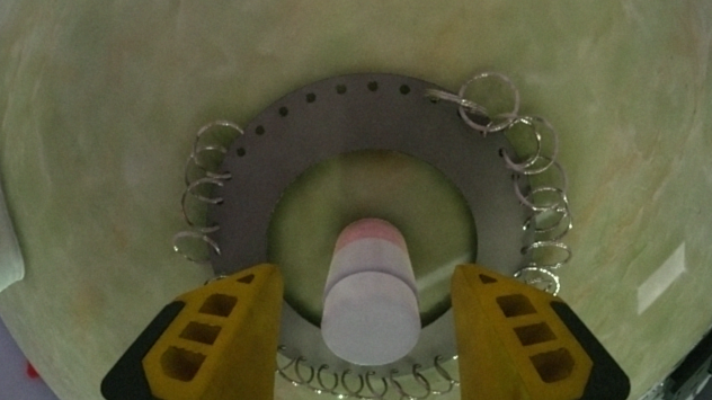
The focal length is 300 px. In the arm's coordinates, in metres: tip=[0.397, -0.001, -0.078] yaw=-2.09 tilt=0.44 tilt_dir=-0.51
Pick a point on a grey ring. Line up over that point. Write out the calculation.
Grey ring: at (426, 131)
Where the gripper would land: (367, 253)
Offset right in the image ≈ 0.021 m
Offset up in the image ≈ 0.048 m
Image right, in the arm's axes = (cos(yaw), sin(yaw)) = (cos(-2.09), sin(-2.09)) = (-0.496, -0.868)
Image up, in the arm's axes = (-sin(yaw), cos(yaw)) = (0.868, -0.496)
Move = offset right · image right + offset up · image up = 0.021 · (-0.496, -0.868) + 0.048 · (0.868, -0.496) = (0.031, -0.042) m
Target = tip + move = (0.397, -0.001) + (0.031, -0.042) = (0.428, -0.043) m
Length of the move = √(0.031² + (-0.042)²) = 0.052 m
Lined up before the move (within 0.02 m)? 0.052 ≥ 0.02, so no
